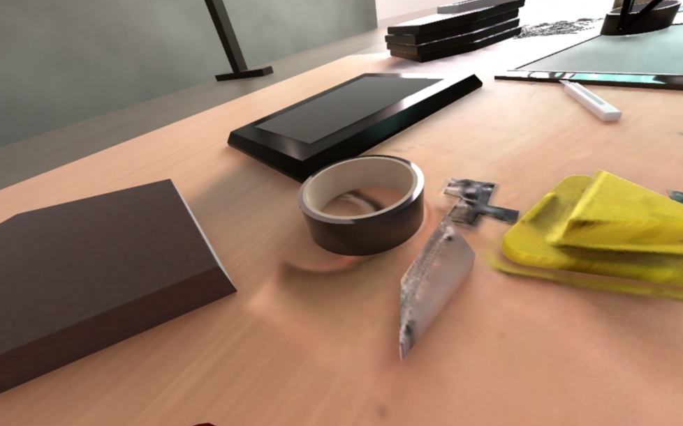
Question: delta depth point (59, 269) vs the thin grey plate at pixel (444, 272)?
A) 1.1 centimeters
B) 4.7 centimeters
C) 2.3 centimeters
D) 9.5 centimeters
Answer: B

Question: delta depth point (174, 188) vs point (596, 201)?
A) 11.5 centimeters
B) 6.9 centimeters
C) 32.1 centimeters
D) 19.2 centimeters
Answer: A

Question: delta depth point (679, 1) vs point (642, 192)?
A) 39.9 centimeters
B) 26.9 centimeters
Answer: B

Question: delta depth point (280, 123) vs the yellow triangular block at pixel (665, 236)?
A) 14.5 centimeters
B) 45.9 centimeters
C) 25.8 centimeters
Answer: C

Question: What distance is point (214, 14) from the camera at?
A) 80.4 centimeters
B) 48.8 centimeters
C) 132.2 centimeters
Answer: C

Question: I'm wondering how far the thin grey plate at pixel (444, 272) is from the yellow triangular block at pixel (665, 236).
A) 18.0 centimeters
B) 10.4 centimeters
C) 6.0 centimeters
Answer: B

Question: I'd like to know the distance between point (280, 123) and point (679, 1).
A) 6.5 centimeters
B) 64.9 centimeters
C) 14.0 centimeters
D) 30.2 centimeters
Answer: B

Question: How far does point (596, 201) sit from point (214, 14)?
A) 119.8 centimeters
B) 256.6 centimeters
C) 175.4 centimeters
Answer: C

